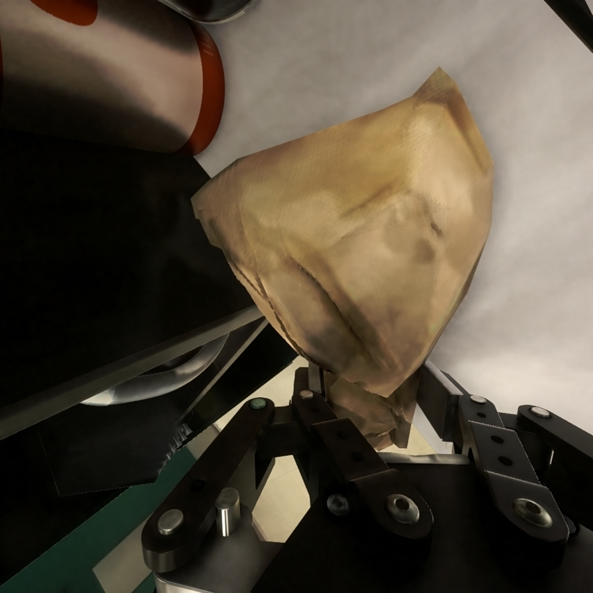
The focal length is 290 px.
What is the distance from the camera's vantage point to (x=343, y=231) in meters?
0.108

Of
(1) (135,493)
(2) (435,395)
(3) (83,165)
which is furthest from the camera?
(1) (135,493)

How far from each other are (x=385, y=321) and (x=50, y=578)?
1.801m

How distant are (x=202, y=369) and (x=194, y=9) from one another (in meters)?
0.252

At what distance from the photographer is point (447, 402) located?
4.65 inches

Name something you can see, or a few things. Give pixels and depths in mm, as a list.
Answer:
- crumpled brown paper bag (352, 259): 111 mm

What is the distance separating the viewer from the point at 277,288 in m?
0.120

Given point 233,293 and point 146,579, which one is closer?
point 233,293

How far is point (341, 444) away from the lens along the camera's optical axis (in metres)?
0.080

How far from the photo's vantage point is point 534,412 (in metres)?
0.105

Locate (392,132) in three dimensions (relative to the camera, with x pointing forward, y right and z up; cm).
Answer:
(11.0, 3.6, 6.1)

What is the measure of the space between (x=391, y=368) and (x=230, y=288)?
11.5 cm

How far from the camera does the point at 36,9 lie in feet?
0.403

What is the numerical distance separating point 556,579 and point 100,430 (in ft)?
2.613

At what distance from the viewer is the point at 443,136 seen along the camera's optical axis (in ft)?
0.352

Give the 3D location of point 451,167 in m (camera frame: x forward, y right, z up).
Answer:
(0.109, 0.057, 0.048)

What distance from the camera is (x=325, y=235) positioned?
0.110 metres

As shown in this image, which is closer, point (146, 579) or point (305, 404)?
point (305, 404)
